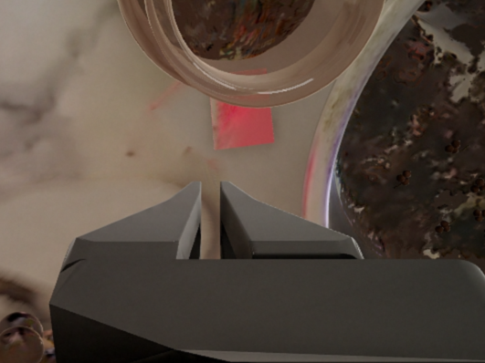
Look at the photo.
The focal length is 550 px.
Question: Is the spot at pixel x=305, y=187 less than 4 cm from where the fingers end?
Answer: no

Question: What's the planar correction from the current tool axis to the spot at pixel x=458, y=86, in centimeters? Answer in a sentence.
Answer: Aligning the claw with the spot at pixel x=458, y=86 in the gripper's own frame takes 13.3 cm to the right and 1.0 cm down.

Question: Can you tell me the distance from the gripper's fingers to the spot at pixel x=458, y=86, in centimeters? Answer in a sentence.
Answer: The separation between the fingertips and the spot at pixel x=458, y=86 measures 18.8 cm.

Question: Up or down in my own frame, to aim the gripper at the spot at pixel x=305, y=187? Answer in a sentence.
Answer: In the end effector's frame, pointing straight at the spot at pixel x=305, y=187 requires the gripper to move down.

